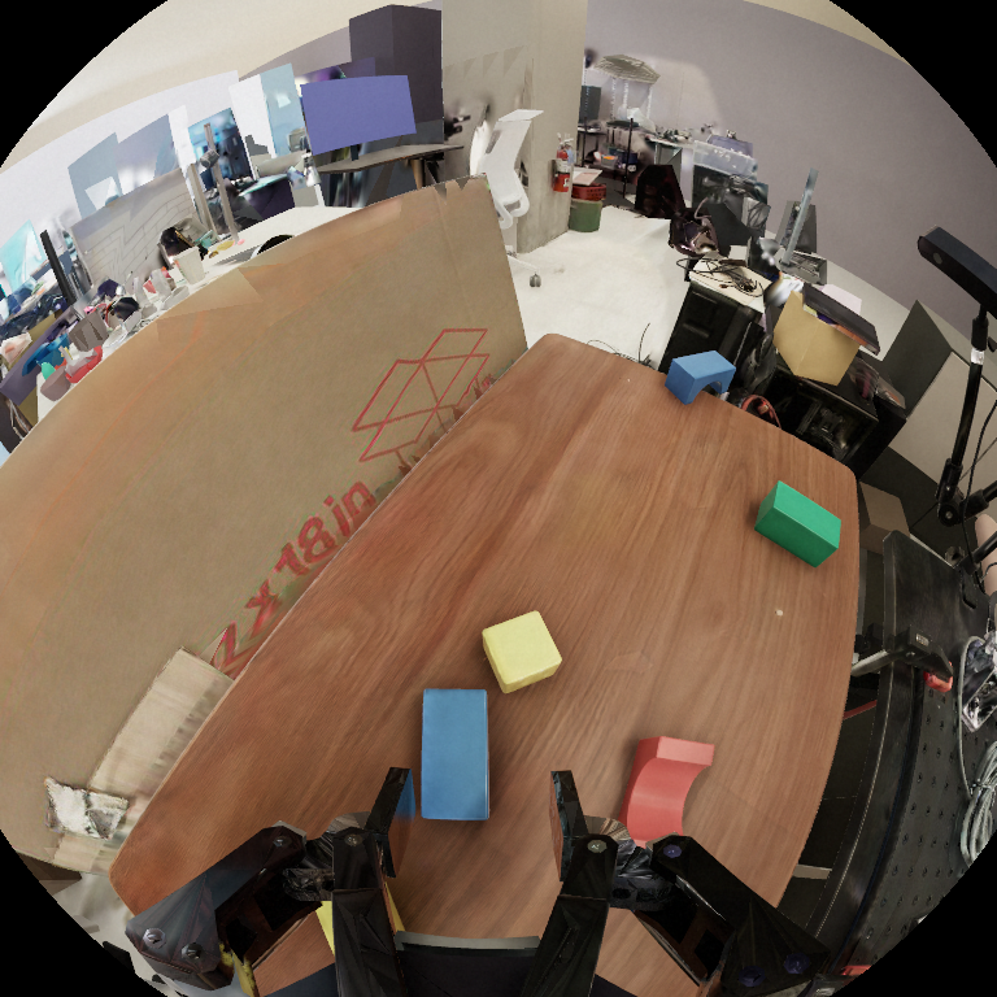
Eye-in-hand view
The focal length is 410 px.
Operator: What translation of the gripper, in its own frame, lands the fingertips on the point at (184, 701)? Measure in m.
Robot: Left 0.182 meters, then down 0.016 meters, then forward 0.054 meters
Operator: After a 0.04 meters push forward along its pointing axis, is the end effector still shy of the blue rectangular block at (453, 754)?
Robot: No
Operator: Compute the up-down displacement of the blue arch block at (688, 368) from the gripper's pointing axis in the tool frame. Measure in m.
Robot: Up 0.221 meters
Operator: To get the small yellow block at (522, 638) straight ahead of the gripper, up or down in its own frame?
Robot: Up
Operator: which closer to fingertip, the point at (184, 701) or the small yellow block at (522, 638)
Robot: The small yellow block at (522, 638)
